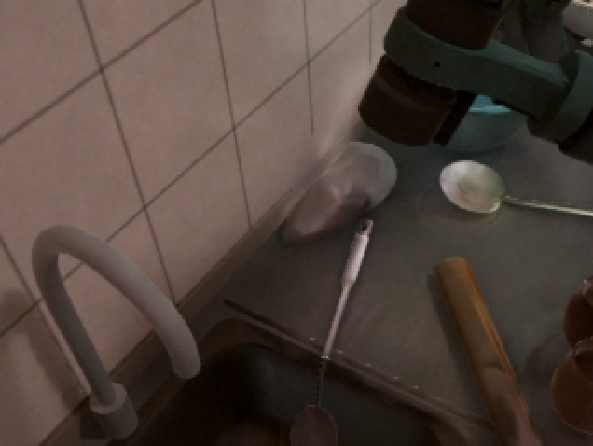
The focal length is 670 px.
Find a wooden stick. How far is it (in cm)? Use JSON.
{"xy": [515, 432], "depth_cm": 66.2}
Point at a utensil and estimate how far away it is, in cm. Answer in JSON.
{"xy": [314, 435], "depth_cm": 78.2}
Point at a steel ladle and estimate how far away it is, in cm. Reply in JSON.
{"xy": [489, 191], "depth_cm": 94.0}
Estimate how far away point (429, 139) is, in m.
0.475
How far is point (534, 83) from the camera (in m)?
0.441
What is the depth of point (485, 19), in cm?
41.1
